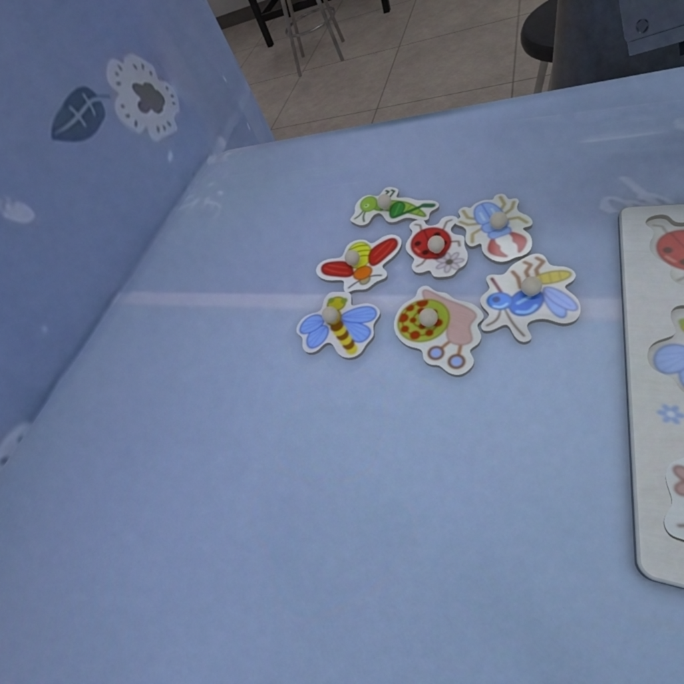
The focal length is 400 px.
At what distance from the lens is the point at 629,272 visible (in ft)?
0.800

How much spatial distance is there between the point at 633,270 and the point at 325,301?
0.664ft

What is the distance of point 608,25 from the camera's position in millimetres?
389

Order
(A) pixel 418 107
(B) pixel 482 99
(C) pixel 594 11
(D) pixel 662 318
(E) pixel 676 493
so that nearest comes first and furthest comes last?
(E) pixel 676 493, (D) pixel 662 318, (C) pixel 594 11, (B) pixel 482 99, (A) pixel 418 107

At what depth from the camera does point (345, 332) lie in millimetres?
294

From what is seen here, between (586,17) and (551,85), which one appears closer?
(586,17)

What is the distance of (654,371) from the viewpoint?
8.26 inches

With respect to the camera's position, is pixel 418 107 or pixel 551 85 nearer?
pixel 551 85

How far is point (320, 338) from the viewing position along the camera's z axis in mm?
298

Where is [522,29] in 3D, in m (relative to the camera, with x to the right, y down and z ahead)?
(0.451, -0.781, 1.010)

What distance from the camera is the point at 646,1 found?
0.545ft

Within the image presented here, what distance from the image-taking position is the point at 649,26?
171 millimetres

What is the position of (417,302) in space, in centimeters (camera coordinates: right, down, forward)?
(5.4, -2.8, 28.8)

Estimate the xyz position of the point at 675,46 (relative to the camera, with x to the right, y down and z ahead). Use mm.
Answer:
(319, -282, 387)

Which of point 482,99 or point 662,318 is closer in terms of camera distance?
point 662,318

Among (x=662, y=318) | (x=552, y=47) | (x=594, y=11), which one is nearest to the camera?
(x=662, y=318)

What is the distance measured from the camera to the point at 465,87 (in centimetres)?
179.2

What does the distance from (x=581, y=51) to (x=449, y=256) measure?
1.046 feet

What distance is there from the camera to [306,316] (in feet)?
1.033

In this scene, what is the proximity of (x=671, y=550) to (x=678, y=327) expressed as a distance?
11.7 cm

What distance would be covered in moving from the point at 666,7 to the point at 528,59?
6.705ft

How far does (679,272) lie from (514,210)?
11.2 centimetres
